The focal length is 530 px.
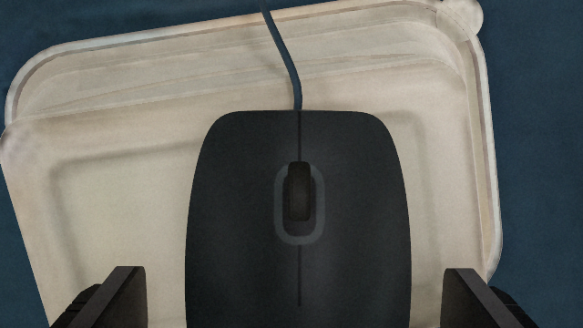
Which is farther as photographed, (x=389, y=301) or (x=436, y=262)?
(x=436, y=262)

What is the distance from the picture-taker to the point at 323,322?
0.131m

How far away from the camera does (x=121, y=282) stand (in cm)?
13.1

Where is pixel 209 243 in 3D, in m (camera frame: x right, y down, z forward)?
(-0.021, 0.021, 0.138)

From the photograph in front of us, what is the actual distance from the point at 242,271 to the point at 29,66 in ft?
0.418

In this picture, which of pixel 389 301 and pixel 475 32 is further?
pixel 475 32

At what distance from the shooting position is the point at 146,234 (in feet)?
0.546

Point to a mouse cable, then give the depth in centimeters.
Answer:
(297, 83), 14.6 centimeters

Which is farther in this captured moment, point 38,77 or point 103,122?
point 38,77

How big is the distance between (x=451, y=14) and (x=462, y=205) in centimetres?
7.7

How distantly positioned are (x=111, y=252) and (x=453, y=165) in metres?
0.110

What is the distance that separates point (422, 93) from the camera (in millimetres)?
155

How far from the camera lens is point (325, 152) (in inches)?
5.39

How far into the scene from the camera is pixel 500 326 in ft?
0.367

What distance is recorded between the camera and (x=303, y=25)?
0.199 metres

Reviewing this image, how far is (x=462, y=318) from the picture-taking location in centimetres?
13.1

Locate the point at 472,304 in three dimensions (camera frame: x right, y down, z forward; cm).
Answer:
(4.2, 3.3, 12.4)

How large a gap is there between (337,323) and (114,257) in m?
0.078
